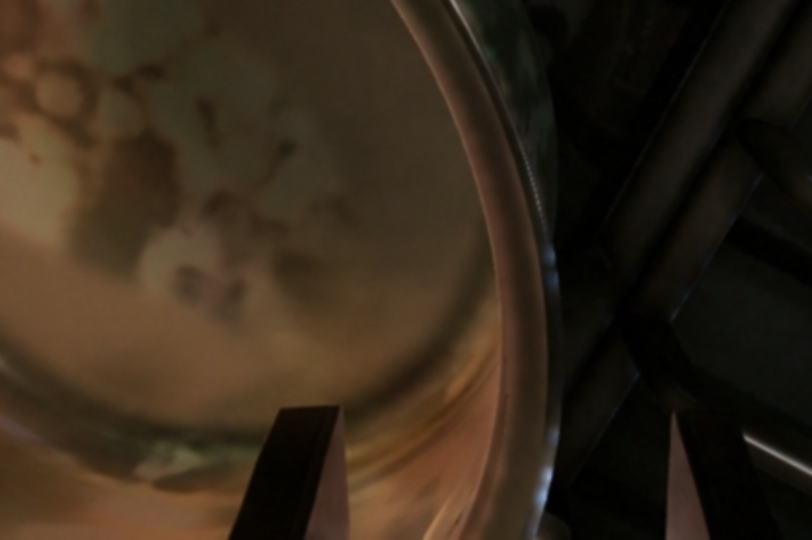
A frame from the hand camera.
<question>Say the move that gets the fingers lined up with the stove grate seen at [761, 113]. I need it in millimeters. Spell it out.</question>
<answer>fifty-eight millimetres to the right / seven millimetres up</answer>
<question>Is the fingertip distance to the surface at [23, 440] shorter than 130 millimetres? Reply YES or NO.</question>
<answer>NO</answer>
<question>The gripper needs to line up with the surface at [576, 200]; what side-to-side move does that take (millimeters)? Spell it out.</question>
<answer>twenty millimetres to the right</answer>
